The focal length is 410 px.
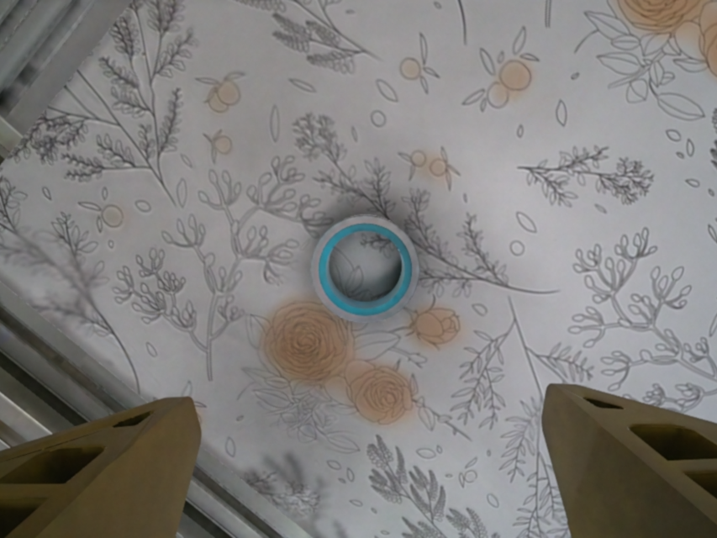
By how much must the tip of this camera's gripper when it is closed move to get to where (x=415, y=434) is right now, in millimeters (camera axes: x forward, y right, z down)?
(90, 24, 43)

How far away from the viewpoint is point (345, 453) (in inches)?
7.40

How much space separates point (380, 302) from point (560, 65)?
0.391 ft

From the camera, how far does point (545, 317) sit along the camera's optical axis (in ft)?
0.579

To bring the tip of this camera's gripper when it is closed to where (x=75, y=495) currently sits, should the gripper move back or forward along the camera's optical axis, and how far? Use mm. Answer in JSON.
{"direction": "back", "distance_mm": 36}

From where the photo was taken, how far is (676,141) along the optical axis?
0.541 feet

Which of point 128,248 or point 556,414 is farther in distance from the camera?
point 128,248

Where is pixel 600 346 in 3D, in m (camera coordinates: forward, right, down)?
(0.178, 0.107, 0.034)

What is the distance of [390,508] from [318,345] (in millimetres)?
86

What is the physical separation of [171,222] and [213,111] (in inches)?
1.92

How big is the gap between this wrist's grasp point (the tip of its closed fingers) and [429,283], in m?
0.089

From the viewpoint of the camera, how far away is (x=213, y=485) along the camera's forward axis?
0.221m

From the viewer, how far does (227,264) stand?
0.176 m

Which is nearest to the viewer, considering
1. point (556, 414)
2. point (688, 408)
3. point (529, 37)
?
point (556, 414)

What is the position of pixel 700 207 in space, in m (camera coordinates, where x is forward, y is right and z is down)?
(0.168, 0.144, -0.026)

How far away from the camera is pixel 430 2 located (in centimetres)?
15.9

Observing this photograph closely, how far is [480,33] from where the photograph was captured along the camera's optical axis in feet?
0.527

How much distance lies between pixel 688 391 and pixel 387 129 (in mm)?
177

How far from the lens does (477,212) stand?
0.560 feet

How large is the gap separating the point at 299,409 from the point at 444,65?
158mm

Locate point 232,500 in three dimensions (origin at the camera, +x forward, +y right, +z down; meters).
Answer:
(0.222, -0.067, 0.124)

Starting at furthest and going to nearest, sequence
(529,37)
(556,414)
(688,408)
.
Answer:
(688,408) → (529,37) → (556,414)

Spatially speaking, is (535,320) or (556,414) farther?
(535,320)

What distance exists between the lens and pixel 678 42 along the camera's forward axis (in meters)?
0.159

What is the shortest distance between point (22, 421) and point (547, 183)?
0.833 feet

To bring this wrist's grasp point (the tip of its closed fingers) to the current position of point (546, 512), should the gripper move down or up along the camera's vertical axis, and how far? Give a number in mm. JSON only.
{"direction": "down", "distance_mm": 82}
